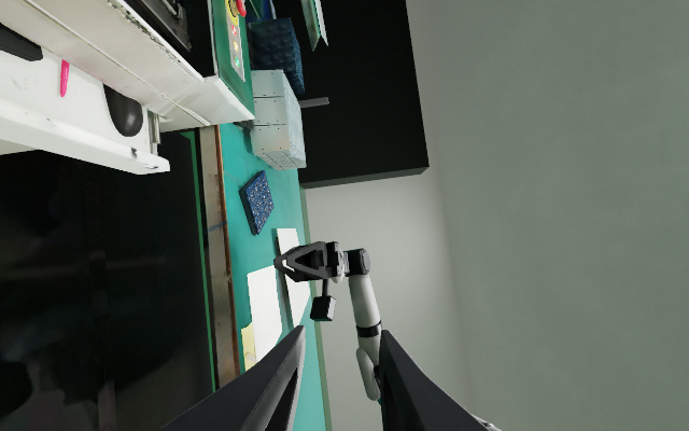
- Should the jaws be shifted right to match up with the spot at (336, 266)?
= Nope
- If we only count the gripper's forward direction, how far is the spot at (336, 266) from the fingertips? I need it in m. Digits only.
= 0.35
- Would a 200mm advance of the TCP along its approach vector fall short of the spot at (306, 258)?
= Yep
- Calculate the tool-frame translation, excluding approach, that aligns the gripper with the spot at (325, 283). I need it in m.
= left 0.05; down 0.21
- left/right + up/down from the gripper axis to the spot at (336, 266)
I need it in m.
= left 0.03; down 0.16
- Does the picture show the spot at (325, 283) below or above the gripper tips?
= Above
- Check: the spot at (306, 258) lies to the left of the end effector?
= Yep
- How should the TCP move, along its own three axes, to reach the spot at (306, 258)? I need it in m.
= left 0.09; down 0.17; forward 0.40
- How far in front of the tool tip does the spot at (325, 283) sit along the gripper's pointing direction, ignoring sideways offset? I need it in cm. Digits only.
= 37
